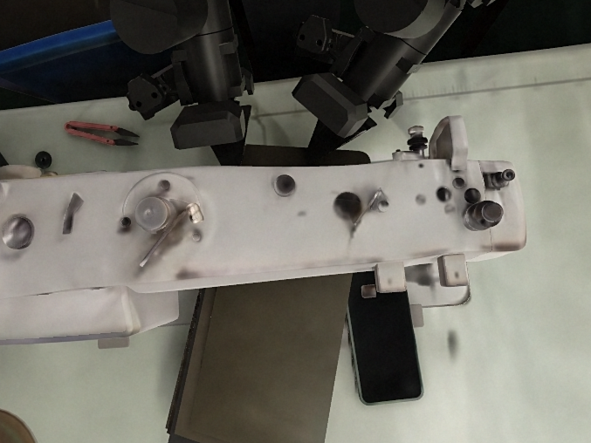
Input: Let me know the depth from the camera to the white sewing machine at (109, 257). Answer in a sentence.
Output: I'd estimate 398 millimeters.
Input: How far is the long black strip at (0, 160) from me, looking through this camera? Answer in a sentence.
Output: The depth is 644 millimeters.
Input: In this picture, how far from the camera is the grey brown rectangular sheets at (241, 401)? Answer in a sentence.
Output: Its depth is about 516 millimeters.
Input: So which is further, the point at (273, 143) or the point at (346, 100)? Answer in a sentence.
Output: My answer is the point at (273, 143).
